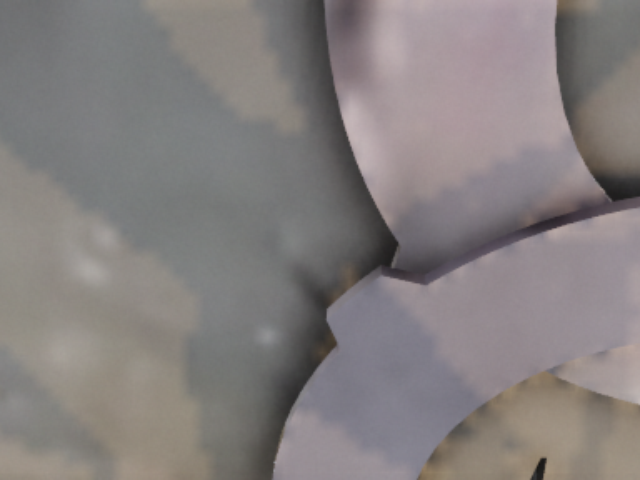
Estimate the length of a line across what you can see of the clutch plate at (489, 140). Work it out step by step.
Actual span ≈ 2.0 cm
Edge pixels: (350, 144), (559, 86)
Apparent span = √((559 − 350)² + (144 − 86)²) = 217 px
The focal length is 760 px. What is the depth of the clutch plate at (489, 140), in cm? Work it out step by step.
Distance = focal length × actual span ÷ apparent span = 760 × 2.0 ÷ 217 = 7.0 cm
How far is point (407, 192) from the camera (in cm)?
7.5
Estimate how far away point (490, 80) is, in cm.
6.9
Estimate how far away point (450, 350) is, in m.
0.08
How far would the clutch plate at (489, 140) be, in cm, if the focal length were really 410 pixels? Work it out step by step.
Distance = focal length × actual span ÷ apparent span = 410 × 2.0 ÷ 217 = 3.8 cm
